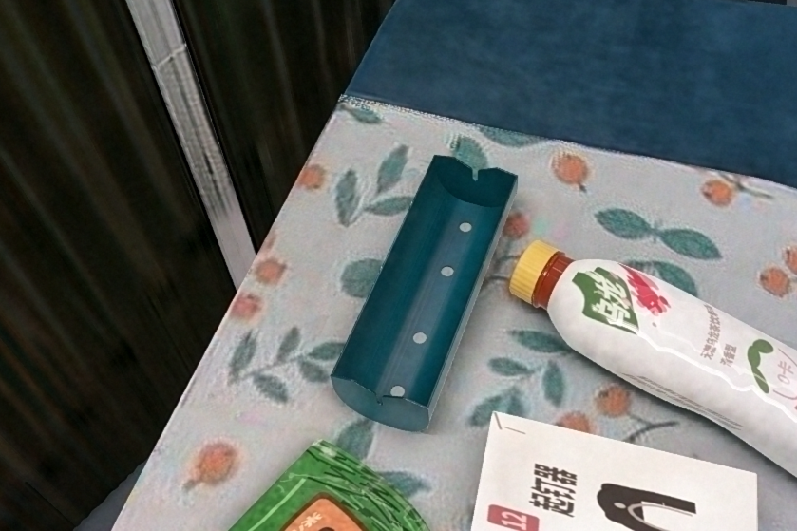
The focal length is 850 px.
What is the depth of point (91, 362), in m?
1.04
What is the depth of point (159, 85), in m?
0.90
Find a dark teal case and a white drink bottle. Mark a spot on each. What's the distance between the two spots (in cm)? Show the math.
Dark teal case: at (450, 195), depth ≈ 58.7 cm
White drink bottle: at (794, 395), depth ≈ 42.4 cm
Gap across the image ≈ 18.5 cm
Depth gap = 58.7 - 42.4 = 16.3 cm
Distance = √(gap across the image² + depth gap²) = √(18.5² + 16.3²) = 24.7 cm
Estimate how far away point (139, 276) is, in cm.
102.8
